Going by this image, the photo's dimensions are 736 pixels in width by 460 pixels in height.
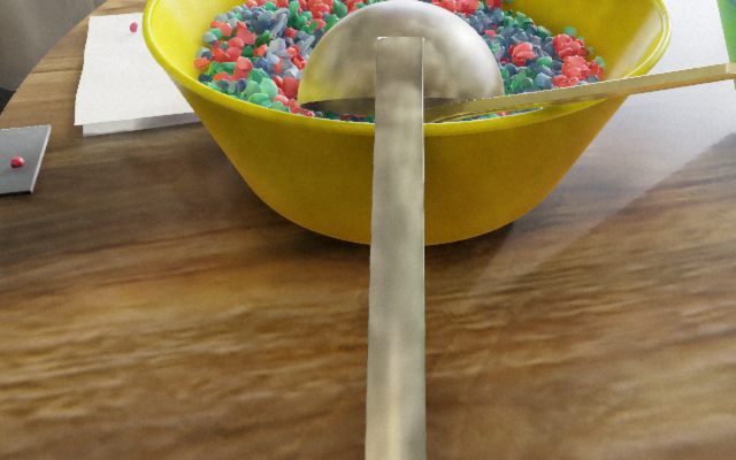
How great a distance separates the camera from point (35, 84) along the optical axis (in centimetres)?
36.4

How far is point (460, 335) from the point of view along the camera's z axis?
0.233 m

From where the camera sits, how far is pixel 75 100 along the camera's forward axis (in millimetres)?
351

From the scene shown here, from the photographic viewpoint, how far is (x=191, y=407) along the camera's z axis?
0.698 feet

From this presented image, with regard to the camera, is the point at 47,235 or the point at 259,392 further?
the point at 47,235

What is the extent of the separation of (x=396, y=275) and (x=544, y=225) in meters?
0.114

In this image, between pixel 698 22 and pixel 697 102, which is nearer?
pixel 697 102

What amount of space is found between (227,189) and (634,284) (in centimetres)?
15.0

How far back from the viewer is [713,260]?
259 mm

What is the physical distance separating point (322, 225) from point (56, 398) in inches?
3.70

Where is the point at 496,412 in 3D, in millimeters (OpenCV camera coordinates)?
(35, 49, 210)

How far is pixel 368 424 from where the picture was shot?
0.159 metres

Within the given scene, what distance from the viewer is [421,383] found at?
16.3cm

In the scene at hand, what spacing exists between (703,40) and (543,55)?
0.148 meters

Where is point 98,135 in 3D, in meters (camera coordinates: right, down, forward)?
(-0.113, -0.040, 0.327)

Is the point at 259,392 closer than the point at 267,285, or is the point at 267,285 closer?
the point at 259,392

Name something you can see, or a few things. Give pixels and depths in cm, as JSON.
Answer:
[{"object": "silver serving spoon", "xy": [359, 70], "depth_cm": 21.0}, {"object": "beige stick", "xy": [574, 92], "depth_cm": 18.9}]

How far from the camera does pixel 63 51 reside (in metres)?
0.392
